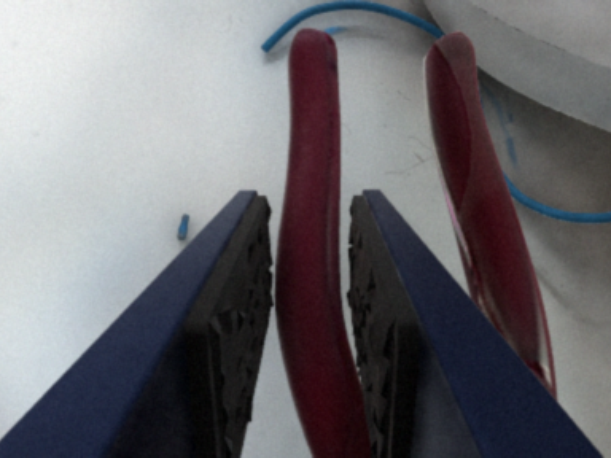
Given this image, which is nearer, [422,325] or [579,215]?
[422,325]

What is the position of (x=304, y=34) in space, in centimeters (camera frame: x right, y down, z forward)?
(0.0, -4.7, 10.4)

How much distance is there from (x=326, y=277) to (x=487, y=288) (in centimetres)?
3.6

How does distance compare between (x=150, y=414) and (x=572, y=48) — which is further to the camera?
(x=572, y=48)

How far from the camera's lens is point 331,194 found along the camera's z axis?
0.305 ft

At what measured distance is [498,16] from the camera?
0.199m

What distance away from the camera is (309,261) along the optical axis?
0.087 metres

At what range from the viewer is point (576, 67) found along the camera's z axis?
18.1 cm

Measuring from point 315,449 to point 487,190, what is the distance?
65 millimetres

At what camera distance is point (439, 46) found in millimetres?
107

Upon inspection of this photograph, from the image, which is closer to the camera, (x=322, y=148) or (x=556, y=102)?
(x=322, y=148)

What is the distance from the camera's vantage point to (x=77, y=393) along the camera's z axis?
1.17 inches

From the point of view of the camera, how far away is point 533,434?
25 mm

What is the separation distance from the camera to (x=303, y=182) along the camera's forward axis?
0.093 metres

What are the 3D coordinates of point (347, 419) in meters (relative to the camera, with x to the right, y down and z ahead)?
(0.008, 0.036, 0.080)
